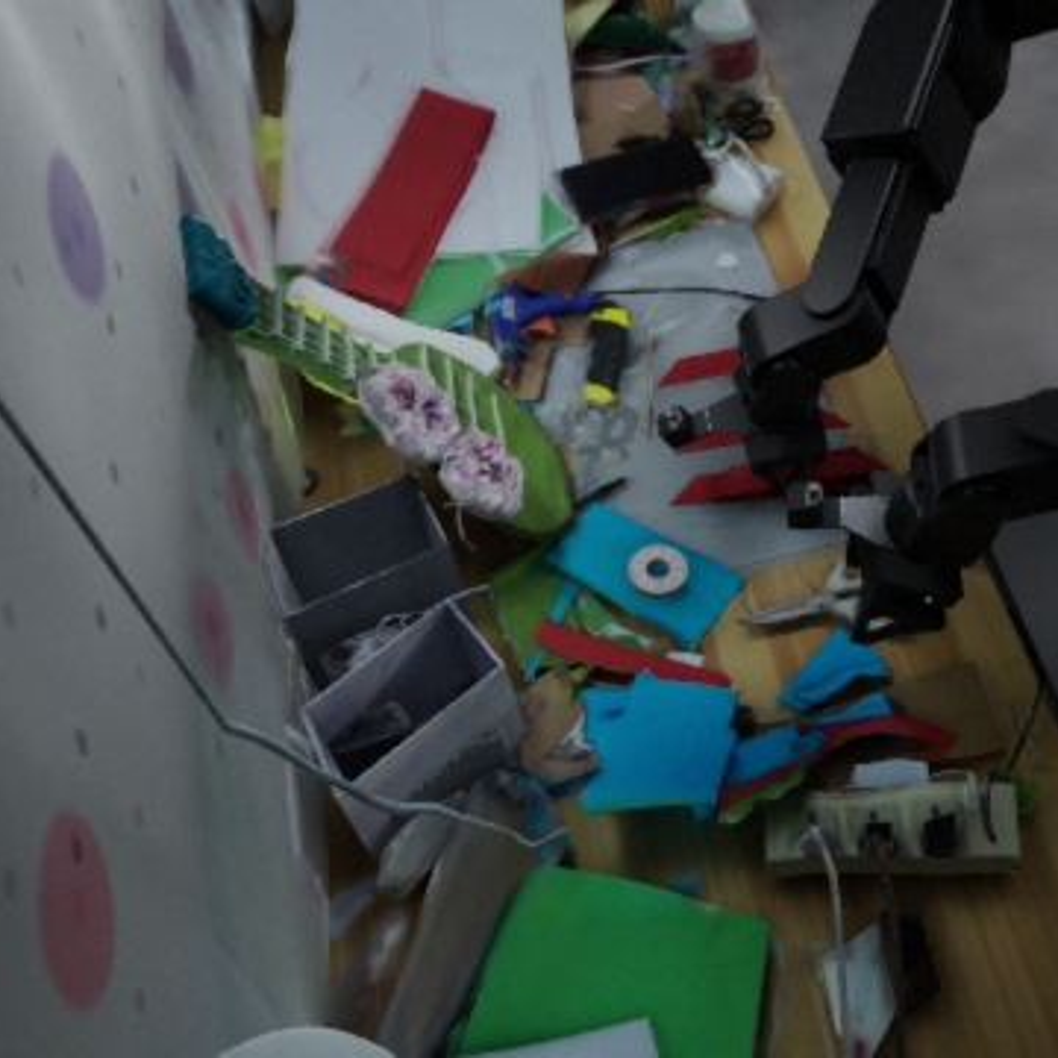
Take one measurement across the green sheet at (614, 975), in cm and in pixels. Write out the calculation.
Actual span ≈ 19.6 cm
Opposite edges: (493, 960), (760, 995)
Span in the image = sqrt((760 - 493)^2 + (995 - 960)^2) = 269 px
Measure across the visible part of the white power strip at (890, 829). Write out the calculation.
Actual span ≈ 18.4 cm
Opposite edges: (767, 831), (1016, 827)
Span in the image = sqrt((1016 - 767)^2 + (831 - 827)^2) = 249 px
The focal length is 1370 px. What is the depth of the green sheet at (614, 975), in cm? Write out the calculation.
Distance = focal length * actual span / span in the image = 1370 * 19.6 / 269 = 99.8 cm
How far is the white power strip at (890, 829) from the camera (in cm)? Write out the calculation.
Distance = focal length * actual span / span in the image = 1370 * 18.4 / 249 = 101.2 cm
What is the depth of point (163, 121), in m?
1.116
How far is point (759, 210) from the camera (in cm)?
147.5
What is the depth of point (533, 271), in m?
1.414
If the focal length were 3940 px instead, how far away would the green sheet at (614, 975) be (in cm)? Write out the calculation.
Distance = focal length * actual span / span in the image = 3940 * 19.6 / 269 = 287.1 cm
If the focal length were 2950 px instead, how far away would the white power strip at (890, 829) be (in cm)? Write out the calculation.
Distance = focal length * actual span / span in the image = 2950 * 18.4 / 249 = 218.0 cm
